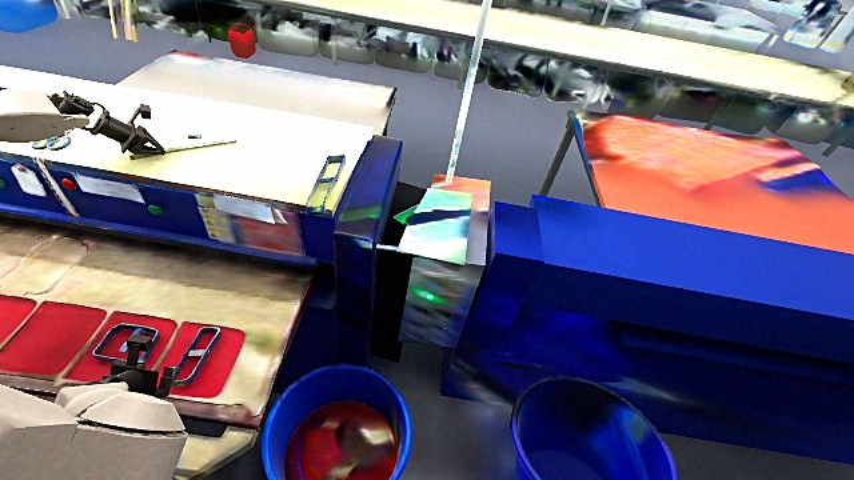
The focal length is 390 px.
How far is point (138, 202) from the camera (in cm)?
119.3
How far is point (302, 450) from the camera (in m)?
1.476
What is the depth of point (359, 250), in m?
1.166
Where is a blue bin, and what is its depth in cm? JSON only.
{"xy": [364, 384], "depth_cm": 162.7}
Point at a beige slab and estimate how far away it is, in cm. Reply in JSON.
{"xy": [116, 275], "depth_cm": 127.6}
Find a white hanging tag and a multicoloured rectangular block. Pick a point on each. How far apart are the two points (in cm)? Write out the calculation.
White hanging tag: pixel (28, 184), depth ≈ 117.5 cm
Multicoloured rectangular block: pixel (450, 226), depth ≈ 123.8 cm
Offset across the image ≈ 128.1 cm
Depth offset = 123.8 - 117.5 = 6.3 cm
Straight-line distance = √(offset across the image² + depth offset²) = √(128.1² + 6.3²) = 128.3 cm
